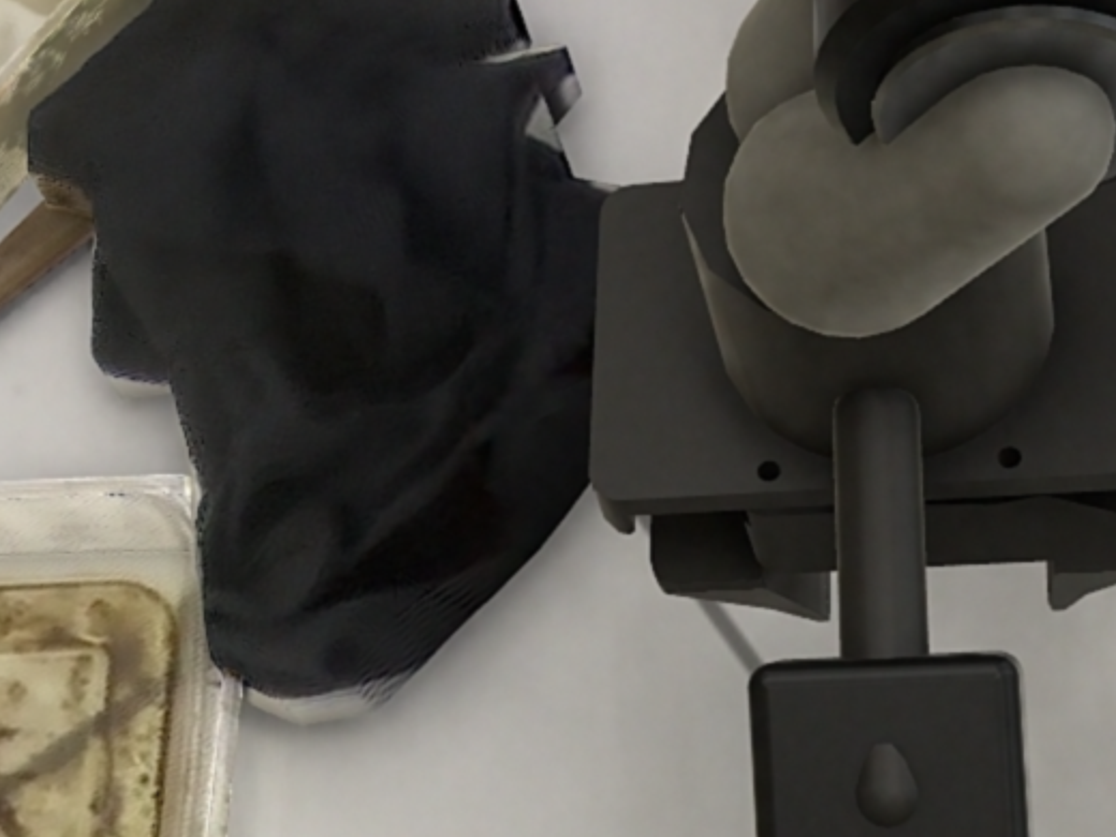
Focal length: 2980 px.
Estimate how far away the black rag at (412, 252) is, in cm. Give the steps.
Actual size ≈ 13.9 cm
Endpoints: (100, 371), (599, 182)
Apparent size = √((599 - 100)² + (371 - 182)²) = 534 px
Depth = focal length · actual size / apparent size = 2980 · 13.9 / 534 = 77.6 cm
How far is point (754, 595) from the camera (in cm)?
54.0
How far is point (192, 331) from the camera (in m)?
0.758
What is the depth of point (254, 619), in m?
0.710
